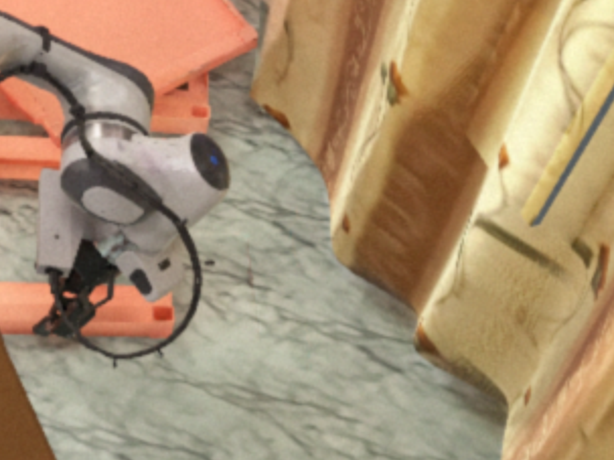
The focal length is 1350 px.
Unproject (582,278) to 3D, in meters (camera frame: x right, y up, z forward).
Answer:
(0.285, -0.050, 1.414)

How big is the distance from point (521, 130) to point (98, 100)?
1.463 ft

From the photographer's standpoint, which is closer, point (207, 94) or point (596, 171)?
point (596, 171)

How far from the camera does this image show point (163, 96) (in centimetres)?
187.3

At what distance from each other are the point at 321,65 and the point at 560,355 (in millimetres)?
488

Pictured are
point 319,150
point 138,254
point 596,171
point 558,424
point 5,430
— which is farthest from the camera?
point 319,150

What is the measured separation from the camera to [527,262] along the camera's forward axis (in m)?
1.451

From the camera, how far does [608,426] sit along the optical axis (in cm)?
130.7

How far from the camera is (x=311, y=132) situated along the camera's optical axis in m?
1.799

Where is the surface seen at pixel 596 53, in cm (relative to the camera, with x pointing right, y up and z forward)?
(25.8, 15.7, 121.7)

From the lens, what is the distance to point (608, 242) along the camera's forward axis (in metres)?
1.350

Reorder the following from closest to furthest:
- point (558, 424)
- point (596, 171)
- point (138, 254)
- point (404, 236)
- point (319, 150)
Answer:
point (596, 171)
point (558, 424)
point (138, 254)
point (404, 236)
point (319, 150)

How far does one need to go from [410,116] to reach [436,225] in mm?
166

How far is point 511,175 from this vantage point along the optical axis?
137.9 centimetres

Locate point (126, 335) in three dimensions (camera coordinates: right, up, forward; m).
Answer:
(-0.226, -0.132, 1.680)

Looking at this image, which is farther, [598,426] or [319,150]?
[319,150]

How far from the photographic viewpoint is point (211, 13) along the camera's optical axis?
190.8 centimetres

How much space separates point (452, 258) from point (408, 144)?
0.475 feet

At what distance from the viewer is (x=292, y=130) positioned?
1.836 metres

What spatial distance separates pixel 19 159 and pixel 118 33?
236 millimetres

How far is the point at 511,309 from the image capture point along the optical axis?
1.520 meters

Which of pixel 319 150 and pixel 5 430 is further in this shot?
pixel 319 150

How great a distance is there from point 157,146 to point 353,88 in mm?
321
